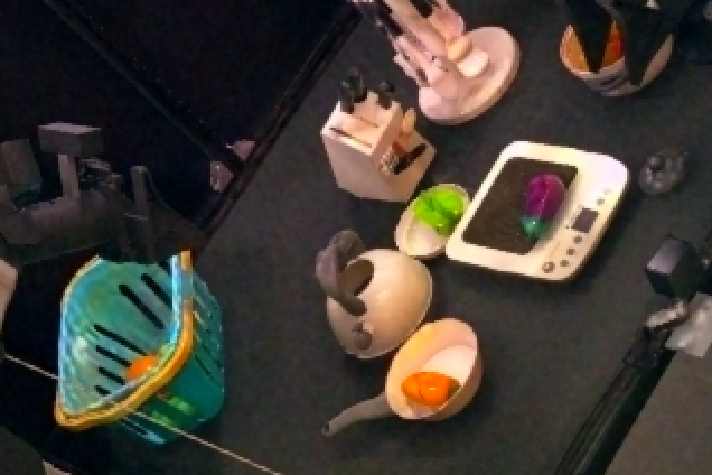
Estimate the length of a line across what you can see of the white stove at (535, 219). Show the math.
Actual span ≈ 15.9 cm
Opposite edges: (504, 275), (576, 150)
Span in pixels = √((576 - 504)² + (275 - 150)²) = 144 px
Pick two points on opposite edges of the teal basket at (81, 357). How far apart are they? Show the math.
Actual span ≈ 19.3 cm
Opposite edges: (58, 348), (223, 348)
Span in pixels = 223 - 58 = 165 px
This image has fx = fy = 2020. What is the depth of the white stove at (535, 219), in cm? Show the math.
Depth = focal length · actual span / span in pixels = 2020 · 15.9 / 144 = 223.0 cm
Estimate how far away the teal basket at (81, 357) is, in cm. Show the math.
Depth = focal length · actual span / span in pixels = 2020 · 19.3 / 165 = 236.3 cm
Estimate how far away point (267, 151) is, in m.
2.572
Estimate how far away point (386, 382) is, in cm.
216.7
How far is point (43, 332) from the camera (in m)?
2.454
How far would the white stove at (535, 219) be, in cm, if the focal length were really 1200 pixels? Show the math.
Depth = focal length · actual span / span in pixels = 1200 · 15.9 / 144 = 132.5 cm
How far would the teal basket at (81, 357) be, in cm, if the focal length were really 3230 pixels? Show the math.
Depth = focal length · actual span / span in pixels = 3230 · 19.3 / 165 = 377.8 cm
